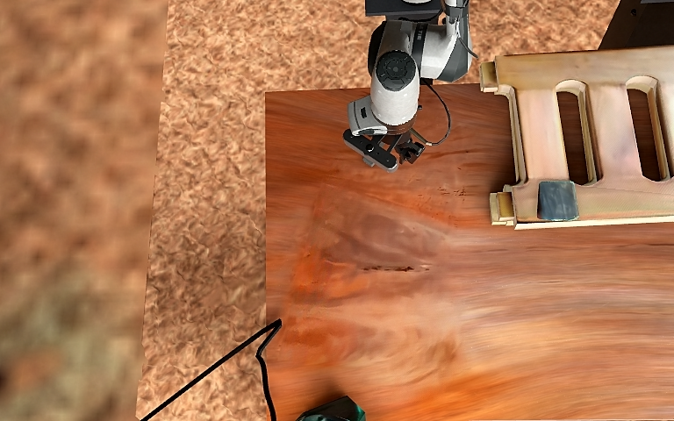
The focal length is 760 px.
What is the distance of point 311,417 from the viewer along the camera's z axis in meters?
1.387

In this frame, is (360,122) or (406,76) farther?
(360,122)

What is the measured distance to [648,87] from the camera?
167.6 centimetres

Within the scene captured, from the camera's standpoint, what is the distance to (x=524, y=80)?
5.440ft

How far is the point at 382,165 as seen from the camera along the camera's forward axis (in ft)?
4.731

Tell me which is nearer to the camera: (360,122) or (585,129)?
(360,122)

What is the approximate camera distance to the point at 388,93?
1.296 metres

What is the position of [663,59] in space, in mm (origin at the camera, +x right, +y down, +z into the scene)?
(710, -330, 1651)

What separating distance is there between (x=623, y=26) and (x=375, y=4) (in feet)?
2.379

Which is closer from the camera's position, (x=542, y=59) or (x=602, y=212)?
(x=602, y=212)

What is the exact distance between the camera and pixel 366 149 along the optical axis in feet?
4.734

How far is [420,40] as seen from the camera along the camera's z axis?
4.384 feet

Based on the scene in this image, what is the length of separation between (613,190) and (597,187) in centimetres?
3.2

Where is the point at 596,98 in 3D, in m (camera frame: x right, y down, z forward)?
(0.558, -0.241, 1.631)

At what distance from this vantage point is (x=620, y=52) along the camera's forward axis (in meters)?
1.664

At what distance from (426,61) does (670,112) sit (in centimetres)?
61.0

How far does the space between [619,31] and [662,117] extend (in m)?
0.559

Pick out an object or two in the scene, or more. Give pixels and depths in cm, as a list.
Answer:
- light wooden slatted panel [617,139]: 159.5 cm
- blue-grey sandpaper sheet [557,199]: 155.3 cm
